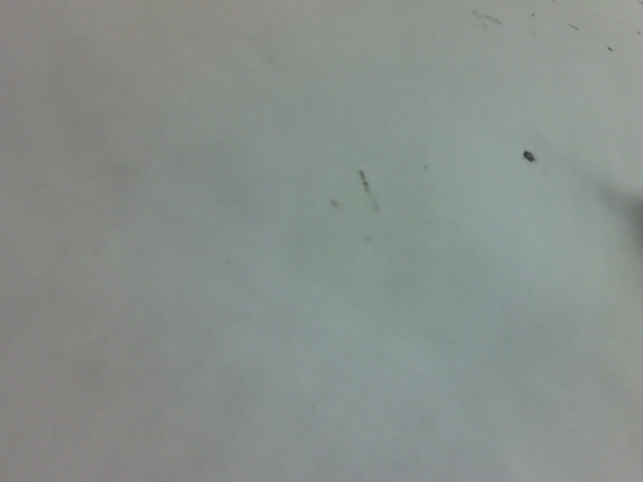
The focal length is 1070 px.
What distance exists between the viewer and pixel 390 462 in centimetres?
29.7

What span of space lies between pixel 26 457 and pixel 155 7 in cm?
13.9

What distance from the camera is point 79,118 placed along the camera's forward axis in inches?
12.05

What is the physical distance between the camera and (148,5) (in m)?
0.327

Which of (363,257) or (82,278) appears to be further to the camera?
(363,257)

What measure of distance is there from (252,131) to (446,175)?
6.4 cm

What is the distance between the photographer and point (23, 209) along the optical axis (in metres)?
0.291

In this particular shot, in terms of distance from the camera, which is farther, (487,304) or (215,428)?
(487,304)

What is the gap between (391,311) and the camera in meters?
0.315

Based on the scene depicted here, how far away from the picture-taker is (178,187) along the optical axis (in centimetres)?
30.8

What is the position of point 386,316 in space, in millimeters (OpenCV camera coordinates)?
(19, 22, 313)

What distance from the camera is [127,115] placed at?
0.311m

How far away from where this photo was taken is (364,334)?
0.309 metres

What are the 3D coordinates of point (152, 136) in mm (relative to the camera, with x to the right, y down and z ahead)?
(-48, -30, 311)

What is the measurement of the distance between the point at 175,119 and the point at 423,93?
0.083m

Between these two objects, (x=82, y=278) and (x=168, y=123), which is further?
(x=168, y=123)

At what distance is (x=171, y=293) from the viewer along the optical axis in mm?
295

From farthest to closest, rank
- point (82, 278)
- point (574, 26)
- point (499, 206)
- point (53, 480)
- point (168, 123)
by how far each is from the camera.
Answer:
point (574, 26) → point (499, 206) → point (168, 123) → point (82, 278) → point (53, 480)

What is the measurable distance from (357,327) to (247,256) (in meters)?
0.038

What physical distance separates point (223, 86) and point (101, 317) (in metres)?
0.082

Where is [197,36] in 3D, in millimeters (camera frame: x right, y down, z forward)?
(-37, -62, 328)

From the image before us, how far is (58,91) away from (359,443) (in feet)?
0.426

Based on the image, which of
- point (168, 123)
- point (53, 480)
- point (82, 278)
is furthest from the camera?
point (168, 123)
